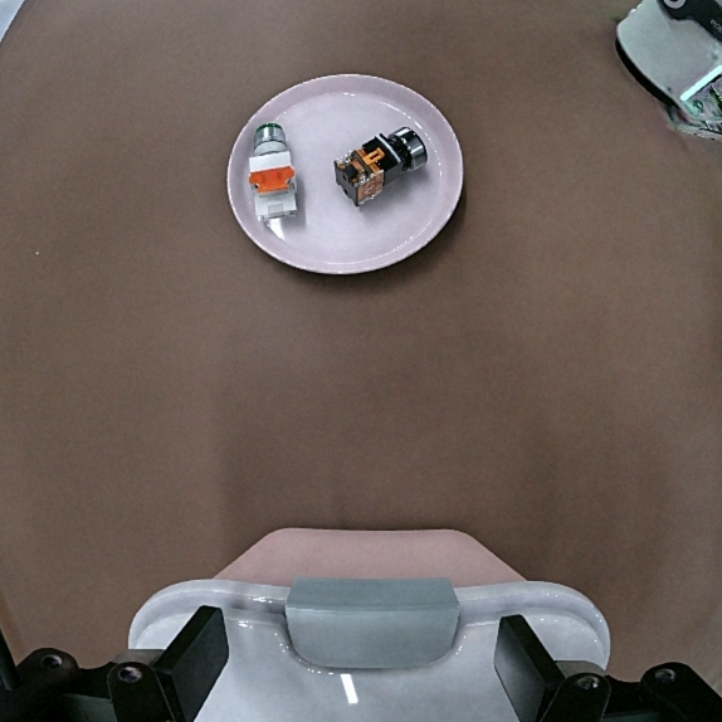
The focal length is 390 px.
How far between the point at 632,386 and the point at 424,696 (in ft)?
0.95

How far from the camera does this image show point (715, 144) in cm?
28.9

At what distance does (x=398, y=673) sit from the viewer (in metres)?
0.12

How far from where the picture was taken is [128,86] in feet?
0.99

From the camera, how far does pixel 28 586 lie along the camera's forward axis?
28.4 cm

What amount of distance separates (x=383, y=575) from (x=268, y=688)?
0.08 meters

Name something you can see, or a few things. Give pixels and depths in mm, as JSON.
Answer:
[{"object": "pink storage box", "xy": [401, 615], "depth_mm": 123}, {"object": "black orange switch", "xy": [411, 154], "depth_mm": 258}, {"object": "green push-button switch", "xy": [264, 177], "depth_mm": 259}]

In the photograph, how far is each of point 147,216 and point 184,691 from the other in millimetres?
343

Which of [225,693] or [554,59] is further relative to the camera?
[554,59]

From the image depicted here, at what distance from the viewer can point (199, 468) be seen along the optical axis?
0.939 feet

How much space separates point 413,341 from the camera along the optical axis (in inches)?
11.30

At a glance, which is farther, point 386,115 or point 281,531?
point 386,115

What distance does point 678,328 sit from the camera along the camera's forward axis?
28.3 cm

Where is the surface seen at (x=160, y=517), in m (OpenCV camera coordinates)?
(-0.171, 0.134, 0.285)

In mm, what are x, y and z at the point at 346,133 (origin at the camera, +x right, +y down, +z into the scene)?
(-13, -191, 291)

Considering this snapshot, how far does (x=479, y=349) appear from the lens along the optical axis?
28.6cm

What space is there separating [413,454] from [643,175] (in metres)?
0.35

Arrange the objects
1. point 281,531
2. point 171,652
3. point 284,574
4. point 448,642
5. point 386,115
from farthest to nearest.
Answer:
point 386,115
point 281,531
point 284,574
point 448,642
point 171,652
